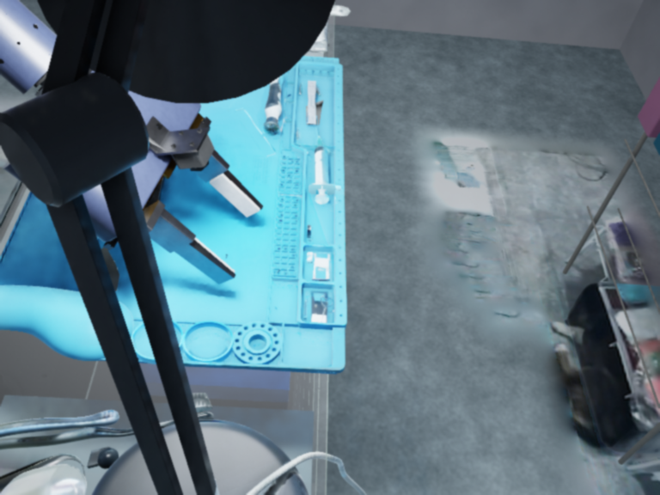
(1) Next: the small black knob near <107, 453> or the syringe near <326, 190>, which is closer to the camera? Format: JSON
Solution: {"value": "small black knob"}
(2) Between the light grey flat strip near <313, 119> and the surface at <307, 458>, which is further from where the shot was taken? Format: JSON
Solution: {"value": "light grey flat strip near <313, 119>"}
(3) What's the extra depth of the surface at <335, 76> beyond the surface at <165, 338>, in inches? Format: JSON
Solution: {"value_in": 19.9}
